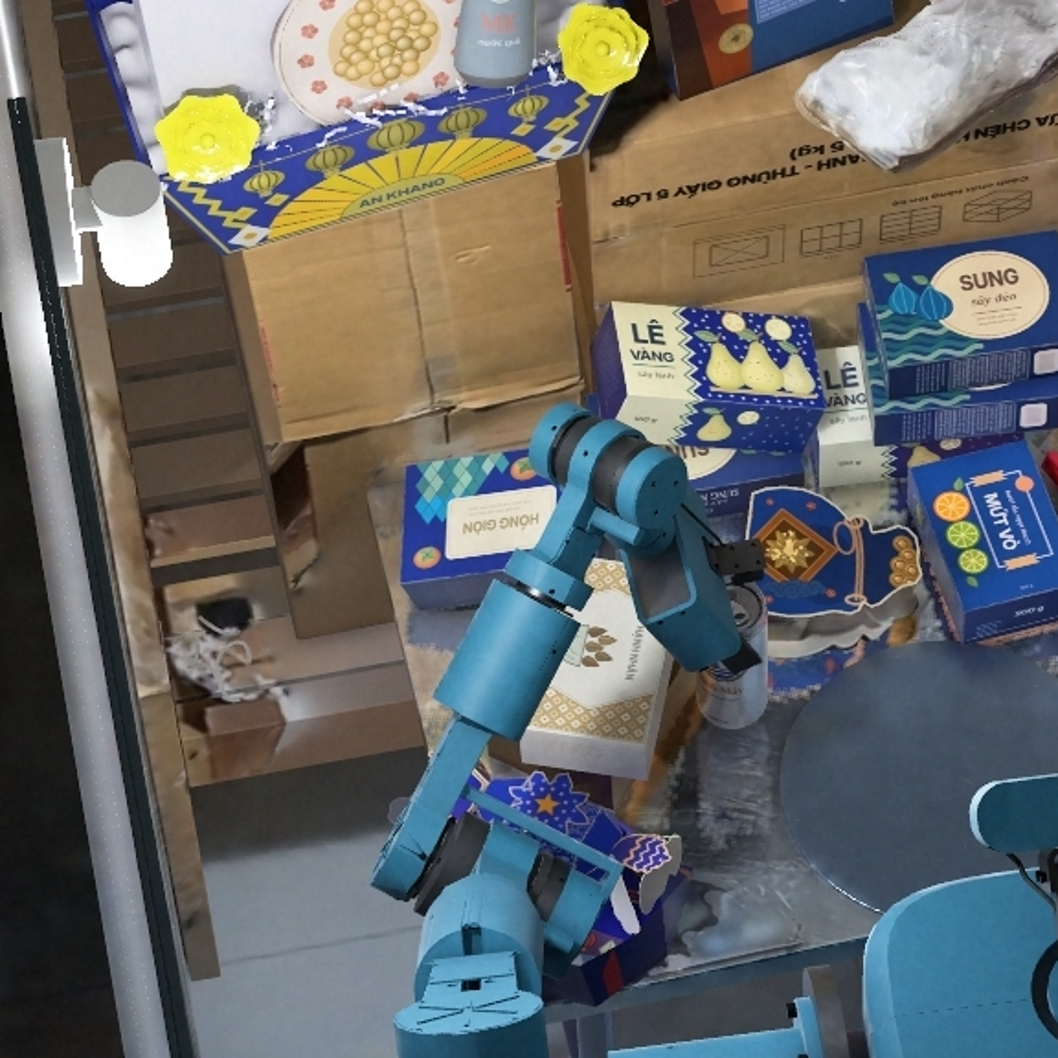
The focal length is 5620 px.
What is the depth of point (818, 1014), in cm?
347.3
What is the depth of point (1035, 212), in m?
4.324
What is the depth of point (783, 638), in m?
4.286
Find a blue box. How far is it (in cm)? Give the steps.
Pixel: (1003, 542)
Opposite edges: (962, 455), (1028, 629)
Size in the image = √((1028 − 962)² + (629 − 455)²) = 186 px
Actual size ≈ 14.8 cm
Distance from the camera = focal length × actual size / size in the image = 5620 × 14.8 / 186 = 447.2 cm
